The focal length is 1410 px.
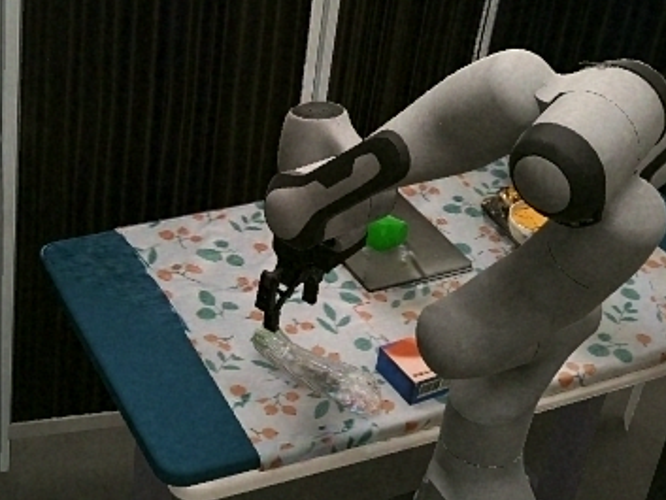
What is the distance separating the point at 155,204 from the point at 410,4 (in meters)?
0.62

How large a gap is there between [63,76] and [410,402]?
85.5 centimetres

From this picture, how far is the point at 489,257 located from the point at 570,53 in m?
0.67

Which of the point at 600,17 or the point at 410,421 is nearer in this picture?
the point at 410,421

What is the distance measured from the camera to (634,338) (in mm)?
2332

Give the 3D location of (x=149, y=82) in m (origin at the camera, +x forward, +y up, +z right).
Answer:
(2.497, 0.300, -0.327)

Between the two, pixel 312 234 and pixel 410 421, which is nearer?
pixel 312 234

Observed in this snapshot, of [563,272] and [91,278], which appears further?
[91,278]

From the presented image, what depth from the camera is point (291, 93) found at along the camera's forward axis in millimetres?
2606

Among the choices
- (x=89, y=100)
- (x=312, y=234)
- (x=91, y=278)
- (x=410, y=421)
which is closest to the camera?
(x=312, y=234)

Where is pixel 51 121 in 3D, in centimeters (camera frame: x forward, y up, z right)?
(247.8, 22.8, -50.0)

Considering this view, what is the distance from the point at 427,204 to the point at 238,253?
40.4cm

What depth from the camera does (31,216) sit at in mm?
2576

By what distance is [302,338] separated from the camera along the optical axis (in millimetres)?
2217

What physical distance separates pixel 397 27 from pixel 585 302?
4.078 ft

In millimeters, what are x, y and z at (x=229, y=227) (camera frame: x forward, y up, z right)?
(2453, 40, -181)

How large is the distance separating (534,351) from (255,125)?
3.438ft

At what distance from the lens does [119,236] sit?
2.39 meters

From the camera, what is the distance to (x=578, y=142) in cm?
142.0

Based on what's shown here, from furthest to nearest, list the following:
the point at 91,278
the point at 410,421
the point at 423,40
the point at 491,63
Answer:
the point at 423,40, the point at 91,278, the point at 410,421, the point at 491,63

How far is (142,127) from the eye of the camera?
8.354 feet

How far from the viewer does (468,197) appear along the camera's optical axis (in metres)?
2.64

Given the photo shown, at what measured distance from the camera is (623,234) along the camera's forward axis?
4.907ft
